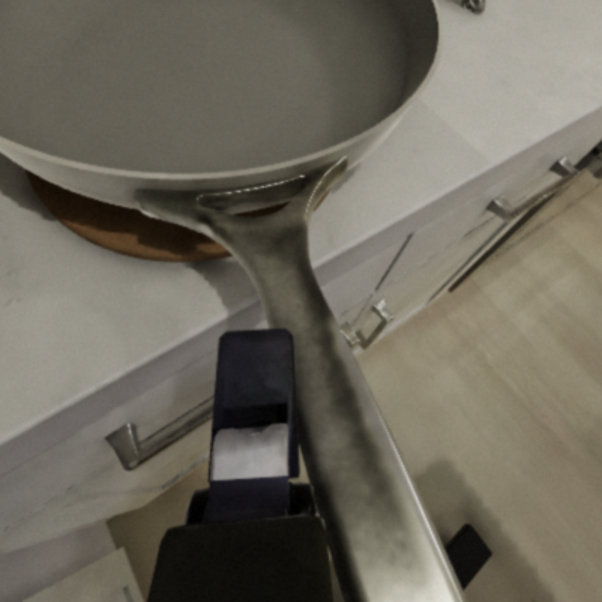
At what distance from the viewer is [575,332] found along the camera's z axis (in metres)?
1.267

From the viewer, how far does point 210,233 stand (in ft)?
0.459

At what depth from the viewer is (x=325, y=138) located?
0.215 metres

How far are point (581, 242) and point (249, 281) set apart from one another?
166.8 cm

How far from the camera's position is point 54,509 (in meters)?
0.400

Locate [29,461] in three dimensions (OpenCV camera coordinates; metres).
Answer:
(-0.164, 0.092, 0.250)

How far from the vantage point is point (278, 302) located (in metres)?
0.123

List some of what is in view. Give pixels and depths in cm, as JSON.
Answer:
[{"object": "pan", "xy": [210, 81], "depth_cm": 22.2}]

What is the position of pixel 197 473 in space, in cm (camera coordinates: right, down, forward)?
(-25.5, 40.6, 101.9)

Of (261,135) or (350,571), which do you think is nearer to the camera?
(350,571)

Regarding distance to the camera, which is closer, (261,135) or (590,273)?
(261,135)

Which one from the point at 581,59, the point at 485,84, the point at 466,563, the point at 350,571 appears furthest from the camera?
the point at 466,563

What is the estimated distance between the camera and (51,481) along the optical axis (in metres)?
0.313

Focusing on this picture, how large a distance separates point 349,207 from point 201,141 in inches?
3.64

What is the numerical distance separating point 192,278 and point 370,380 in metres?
1.012

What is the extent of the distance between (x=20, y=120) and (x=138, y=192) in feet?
0.375

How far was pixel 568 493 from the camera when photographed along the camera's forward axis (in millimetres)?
1084

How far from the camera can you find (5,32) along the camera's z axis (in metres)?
0.202
